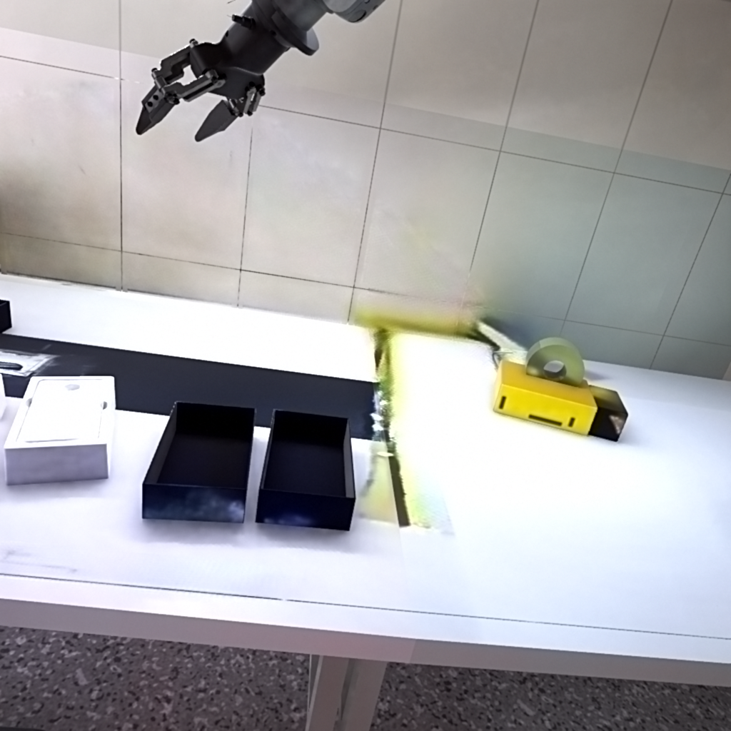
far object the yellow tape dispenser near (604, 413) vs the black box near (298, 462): The yellow tape dispenser.
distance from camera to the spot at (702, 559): 0.653 m.
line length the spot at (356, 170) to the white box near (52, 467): 0.801 m.
